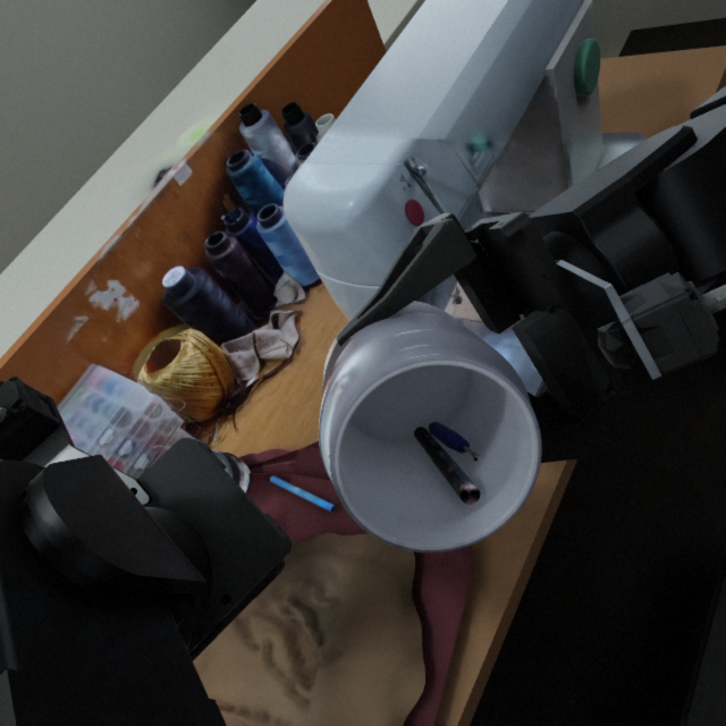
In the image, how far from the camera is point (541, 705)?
98.9 cm

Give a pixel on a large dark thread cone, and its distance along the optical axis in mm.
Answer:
[205,311], 671 mm

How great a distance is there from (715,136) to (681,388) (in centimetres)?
112.0

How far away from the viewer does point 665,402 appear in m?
1.202

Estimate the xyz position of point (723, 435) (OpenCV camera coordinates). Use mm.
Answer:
(750, 150, 1118)

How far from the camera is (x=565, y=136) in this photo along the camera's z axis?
1.554 feet

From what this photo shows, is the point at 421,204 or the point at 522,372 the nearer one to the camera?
the point at 421,204

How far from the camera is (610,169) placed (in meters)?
0.269

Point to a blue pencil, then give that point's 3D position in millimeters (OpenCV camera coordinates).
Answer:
[319, 500], at (-42, 134, 521)

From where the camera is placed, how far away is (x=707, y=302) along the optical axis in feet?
0.608

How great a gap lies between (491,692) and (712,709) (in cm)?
42.3

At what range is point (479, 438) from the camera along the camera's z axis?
10.82 inches

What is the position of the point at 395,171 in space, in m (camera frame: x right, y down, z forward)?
(0.020, -0.120, 0.336)

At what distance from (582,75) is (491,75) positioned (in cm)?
12.8

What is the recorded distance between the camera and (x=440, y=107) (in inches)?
14.16

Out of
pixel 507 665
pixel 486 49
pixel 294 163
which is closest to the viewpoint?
pixel 486 49

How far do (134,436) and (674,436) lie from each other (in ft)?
3.557

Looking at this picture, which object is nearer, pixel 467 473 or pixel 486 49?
pixel 467 473

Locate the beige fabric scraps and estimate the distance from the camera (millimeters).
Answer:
(242, 360), 693 millimeters

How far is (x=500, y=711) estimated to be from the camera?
1.008m

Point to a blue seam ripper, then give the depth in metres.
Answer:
(456, 445), 0.277 metres
